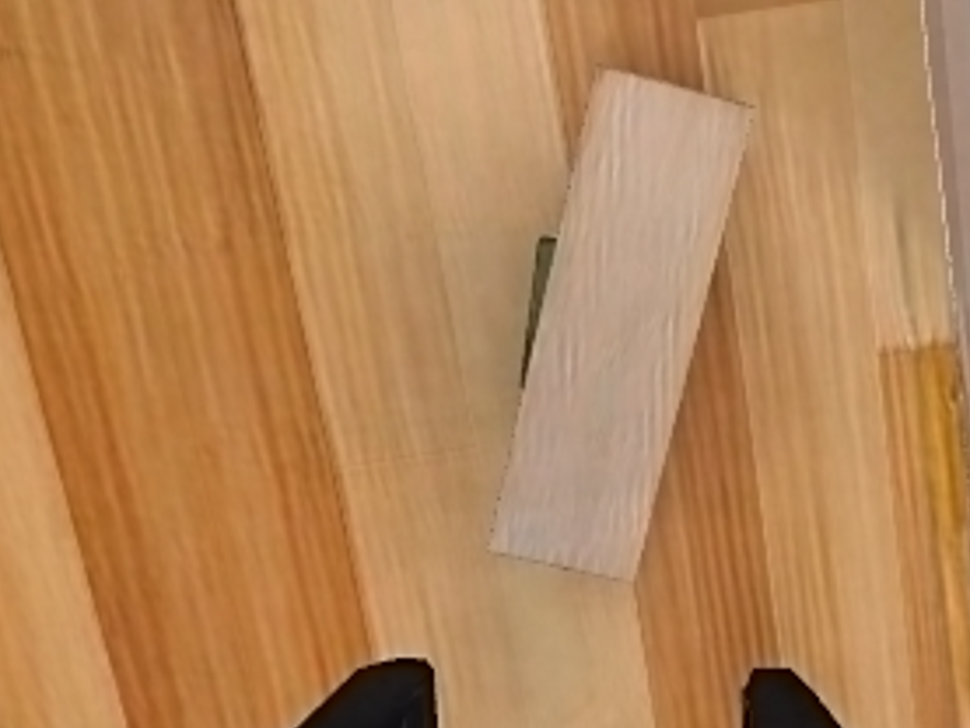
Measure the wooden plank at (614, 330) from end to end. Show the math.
True size ≈ 9.0 cm
Endpoints: (555, 566), (676, 84)
Size in the image = √((676 - 555)² + (566 - 84)²) = 497 px
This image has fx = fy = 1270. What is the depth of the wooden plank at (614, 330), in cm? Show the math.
Depth = focal length · true size / size in the image = 1270 · 9.0 / 497 = 23.0 cm
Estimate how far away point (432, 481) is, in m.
0.281
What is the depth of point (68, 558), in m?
0.281
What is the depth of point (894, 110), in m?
0.266
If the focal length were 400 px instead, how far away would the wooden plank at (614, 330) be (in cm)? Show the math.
Depth = focal length · true size / size in the image = 400 · 9.0 / 497 = 7.2 cm
